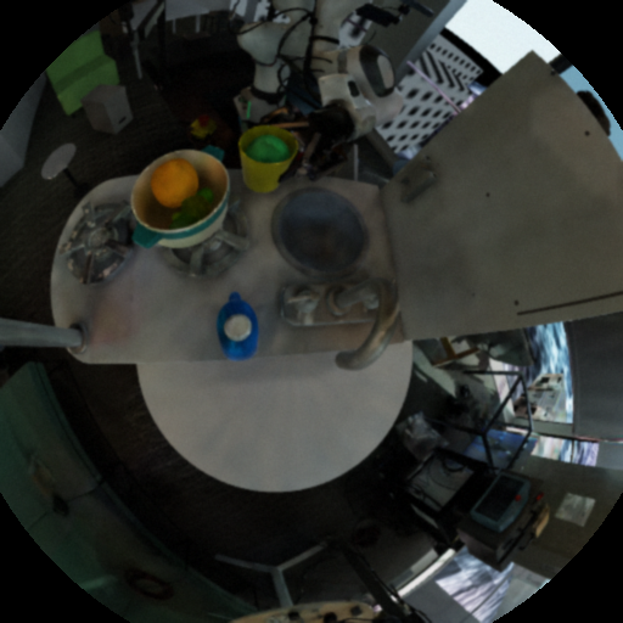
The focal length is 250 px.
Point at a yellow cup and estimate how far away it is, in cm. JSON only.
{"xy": [254, 180], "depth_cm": 30.2}
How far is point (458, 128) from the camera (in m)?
0.225
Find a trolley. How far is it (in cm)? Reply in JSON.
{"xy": [416, 481], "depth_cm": 134.0}
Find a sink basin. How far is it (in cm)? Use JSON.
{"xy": [327, 234], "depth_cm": 44.4}
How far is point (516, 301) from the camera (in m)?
0.196
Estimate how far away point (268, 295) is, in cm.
33.7
